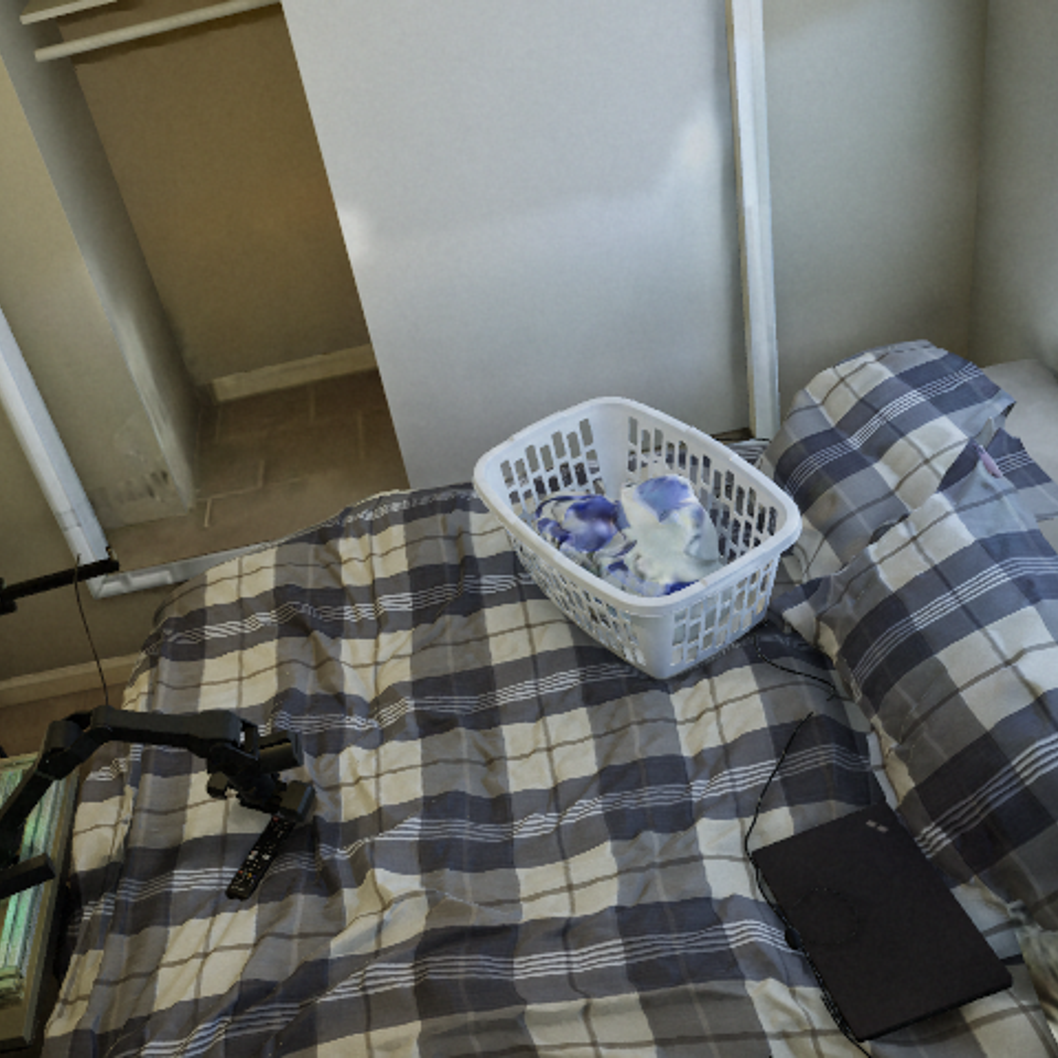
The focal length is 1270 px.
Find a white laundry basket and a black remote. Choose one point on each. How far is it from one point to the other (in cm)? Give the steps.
White laundry basket: at (609, 419), depth ~ 258.5 cm
Black remote: at (274, 832), depth ~ 217.1 cm
Offset in the image plane ~ 98.0 cm
Depth offset = 258.5 - 217.1 = 41.4 cm
Distance = sqrt(offset in the image plane**2 + depth offset**2) = sqrt(98.0**2 + 41.4**2) = 106.4 cm
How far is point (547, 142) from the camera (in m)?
2.811
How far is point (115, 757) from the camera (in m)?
2.416
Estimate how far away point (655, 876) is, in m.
1.938
